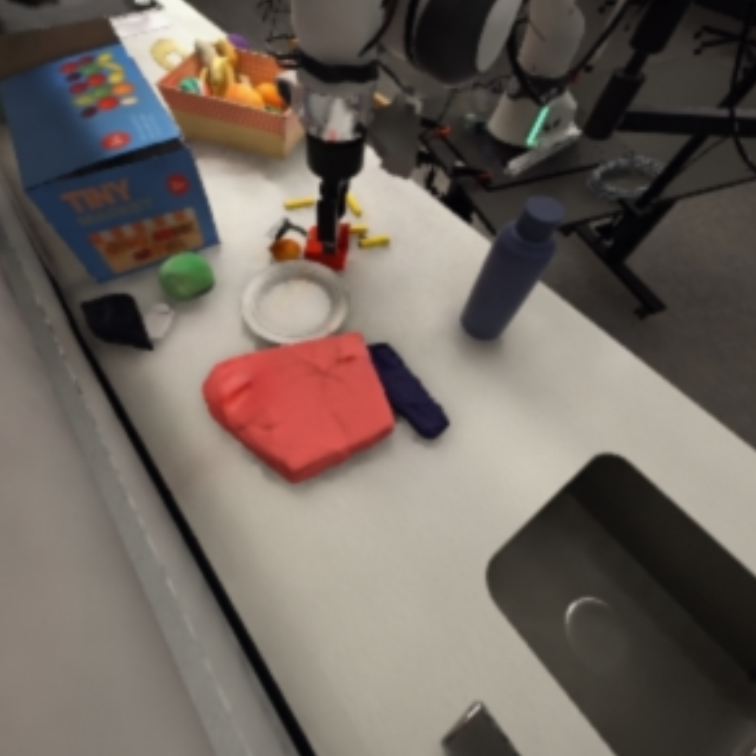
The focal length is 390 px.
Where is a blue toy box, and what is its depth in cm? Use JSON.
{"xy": [81, 167], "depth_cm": 45.9}
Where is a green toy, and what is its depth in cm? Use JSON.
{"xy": [175, 276], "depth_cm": 54.5}
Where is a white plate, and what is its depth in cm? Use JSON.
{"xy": [274, 297], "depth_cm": 58.7}
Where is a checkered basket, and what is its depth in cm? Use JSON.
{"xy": [224, 123], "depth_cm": 72.5}
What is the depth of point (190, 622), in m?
0.308
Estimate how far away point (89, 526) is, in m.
0.292
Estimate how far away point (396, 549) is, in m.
0.423
